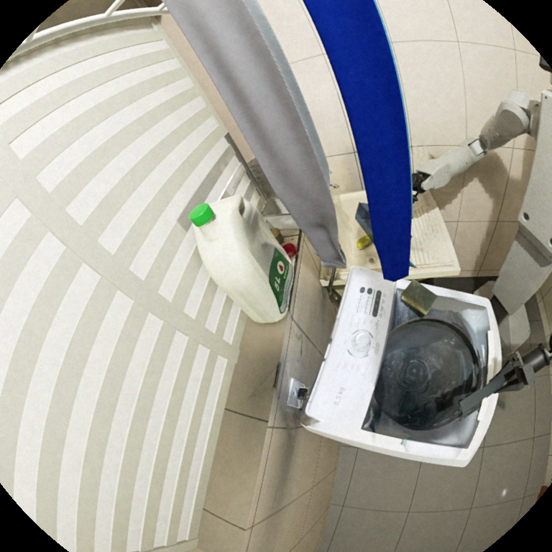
Guess how far the white detergent jug seen at <261, 288> is from the lens. (in millimeters) Just the number.
Answer: 542
Guess how far the grey hanging cloth seen at <281, 152> is from the lens. (in millimeters) Just the number.
Answer: 348
Guess how far the blue hanging cloth seen at <356, 72> is from the lens. (in millimeters) Just the number.
Answer: 166
Guess how far the scrub sponge seen at <414, 295> is from the lens. (in millimeters) Just the number.
Answer: 691
Guess how far the white washing machine seen at <333, 407> is from the lens. (in millimeters) Just the number.
Answer: 592
Guess how far point <269, 361> is from the lens. (in millimeters) Just the number.
Answer: 587
Is point <341, 320> nearer the camera than point <284, 121>, or is it the reverse?
Answer: point <284, 121>
